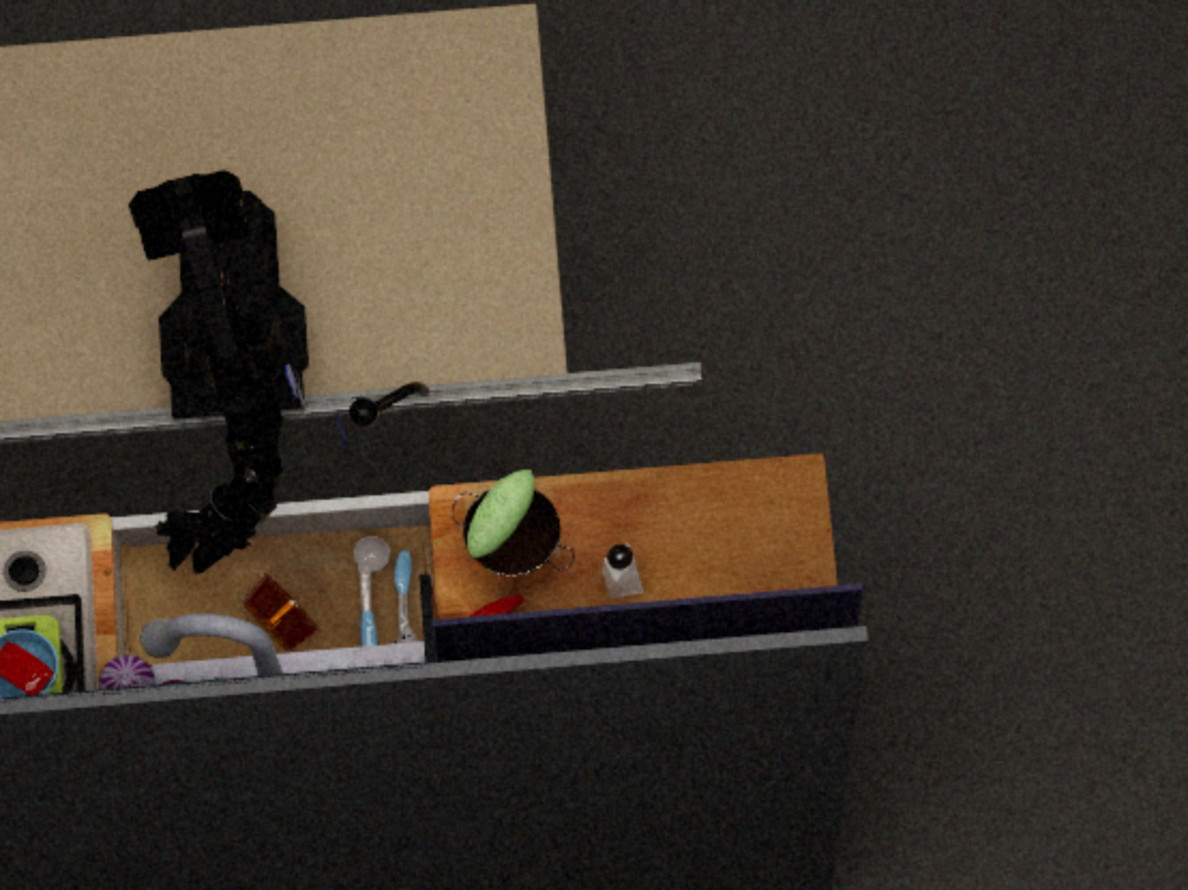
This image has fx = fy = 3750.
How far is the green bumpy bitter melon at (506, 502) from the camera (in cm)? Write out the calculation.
Physical span ≈ 10.6 cm
Edge pixels: (471, 555), (529, 469)
Span in pixels = √((529 − 471)² + (555 − 469)²) = 104 px
Depth = focal length × physical span / span in pixels = 3750 × 10.6 / 104 = 382.2 cm
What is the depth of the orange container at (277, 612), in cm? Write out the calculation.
Physical span ≈ 7.6 cm
Edge pixels: (253, 588), (305, 640)
Span in pixels = √((305 − 253)² + (640 − 588)²) = 74 px
Depth = focal length × physical span / span in pixels = 3750 × 7.6 / 74 = 385.1 cm
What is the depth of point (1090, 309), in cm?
476.7
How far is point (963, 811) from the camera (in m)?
4.57
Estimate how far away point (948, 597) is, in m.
4.65
